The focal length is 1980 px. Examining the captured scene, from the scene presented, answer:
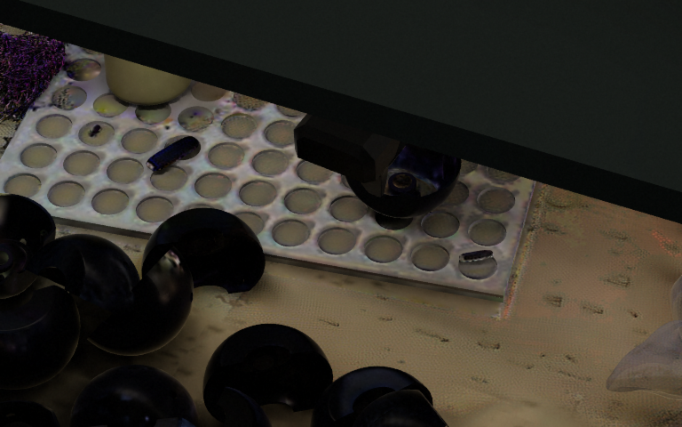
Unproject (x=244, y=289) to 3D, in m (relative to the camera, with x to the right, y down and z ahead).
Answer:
(-0.067, 0.053, 1.381)

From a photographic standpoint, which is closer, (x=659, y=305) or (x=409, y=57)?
(x=409, y=57)

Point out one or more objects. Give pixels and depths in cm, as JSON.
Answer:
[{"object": "black speaker half shell", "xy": [154, 322], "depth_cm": 129.6}, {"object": "speaker housing", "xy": [86, 270], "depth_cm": 130.4}]

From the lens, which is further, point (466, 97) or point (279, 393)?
point (279, 393)

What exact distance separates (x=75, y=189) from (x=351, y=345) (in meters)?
0.252

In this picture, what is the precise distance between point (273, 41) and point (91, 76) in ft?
2.206

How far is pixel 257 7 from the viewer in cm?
90.5

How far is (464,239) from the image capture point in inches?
55.23

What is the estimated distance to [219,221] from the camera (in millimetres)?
1349

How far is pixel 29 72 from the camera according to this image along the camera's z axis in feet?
5.049

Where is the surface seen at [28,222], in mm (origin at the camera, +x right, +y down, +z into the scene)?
(-221, 7, 1400)

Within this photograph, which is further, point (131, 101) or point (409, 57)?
point (131, 101)

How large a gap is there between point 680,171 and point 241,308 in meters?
0.593

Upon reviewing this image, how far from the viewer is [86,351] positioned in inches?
53.01

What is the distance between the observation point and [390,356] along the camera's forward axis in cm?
133.8

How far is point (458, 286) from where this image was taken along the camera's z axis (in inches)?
53.98

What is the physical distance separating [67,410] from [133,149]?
0.809ft

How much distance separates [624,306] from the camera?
4.480 feet
